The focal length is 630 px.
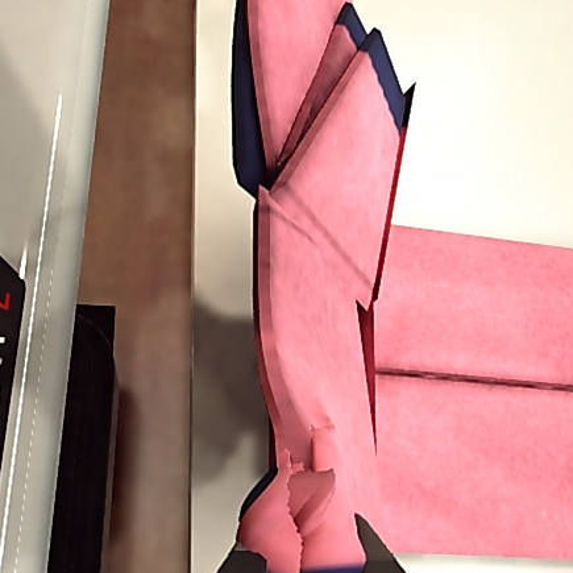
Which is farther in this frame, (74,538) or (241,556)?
(74,538)

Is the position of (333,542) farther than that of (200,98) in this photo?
No

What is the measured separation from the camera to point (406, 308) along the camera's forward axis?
32.4 centimetres

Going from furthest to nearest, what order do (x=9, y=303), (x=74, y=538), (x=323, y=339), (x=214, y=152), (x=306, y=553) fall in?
(x=74, y=538) > (x=214, y=152) > (x=9, y=303) > (x=323, y=339) > (x=306, y=553)

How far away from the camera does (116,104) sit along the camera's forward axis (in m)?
1.236

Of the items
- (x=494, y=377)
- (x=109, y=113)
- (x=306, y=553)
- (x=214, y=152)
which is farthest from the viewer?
(x=109, y=113)

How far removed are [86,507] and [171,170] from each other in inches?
25.92

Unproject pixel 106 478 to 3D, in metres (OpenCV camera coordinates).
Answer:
(-0.233, 0.249, 0.801)

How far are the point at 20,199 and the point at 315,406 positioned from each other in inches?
9.83

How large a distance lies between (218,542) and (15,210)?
7.27 inches

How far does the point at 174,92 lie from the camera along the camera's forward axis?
127.3cm

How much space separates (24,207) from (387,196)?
20.0cm

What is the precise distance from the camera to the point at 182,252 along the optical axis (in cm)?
114.6

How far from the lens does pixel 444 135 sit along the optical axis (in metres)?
0.385

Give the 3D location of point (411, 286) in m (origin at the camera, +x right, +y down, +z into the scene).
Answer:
(0.065, 0.000, 0.330)

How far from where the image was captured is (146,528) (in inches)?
37.63

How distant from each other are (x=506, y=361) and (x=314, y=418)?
242 mm

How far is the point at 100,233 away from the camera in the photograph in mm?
1128

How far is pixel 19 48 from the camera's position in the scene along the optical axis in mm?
346

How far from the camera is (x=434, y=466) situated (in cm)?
29.5

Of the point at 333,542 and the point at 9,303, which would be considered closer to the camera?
the point at 333,542

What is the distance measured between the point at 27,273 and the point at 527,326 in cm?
25.4

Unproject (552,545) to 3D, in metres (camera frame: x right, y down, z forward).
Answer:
(0.126, 0.123, 0.292)
